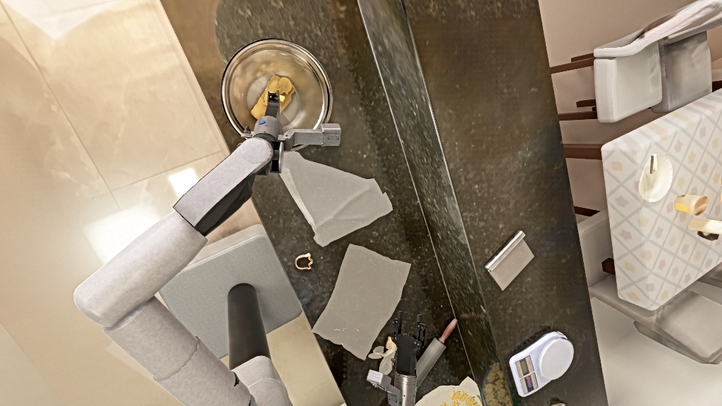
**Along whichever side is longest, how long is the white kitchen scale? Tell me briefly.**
Measured end to end, the white kitchen scale is approximately 0.224 m.

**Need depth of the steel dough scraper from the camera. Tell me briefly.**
The steel dough scraper is at a depth of 1.051 m.

